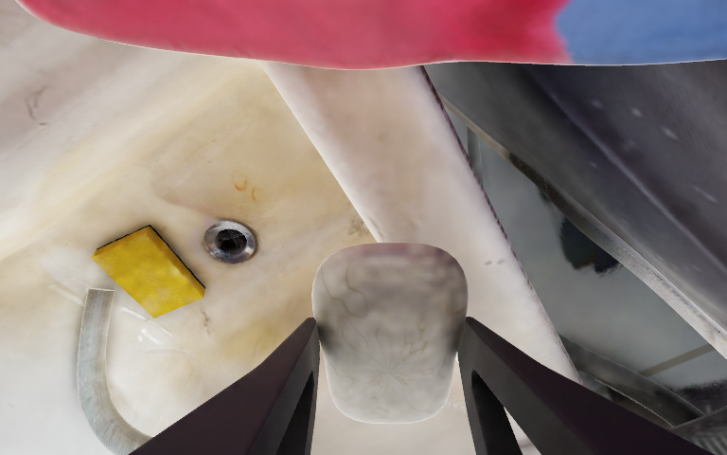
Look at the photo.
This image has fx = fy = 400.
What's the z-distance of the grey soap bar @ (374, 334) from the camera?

4.2 in.

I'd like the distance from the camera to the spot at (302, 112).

4.6 in.

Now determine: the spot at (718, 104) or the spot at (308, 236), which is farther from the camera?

The spot at (308, 236).

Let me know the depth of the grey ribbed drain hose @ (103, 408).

16.1 in.

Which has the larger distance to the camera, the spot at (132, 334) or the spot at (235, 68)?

The spot at (132, 334).

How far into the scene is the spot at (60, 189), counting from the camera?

11.3 in.

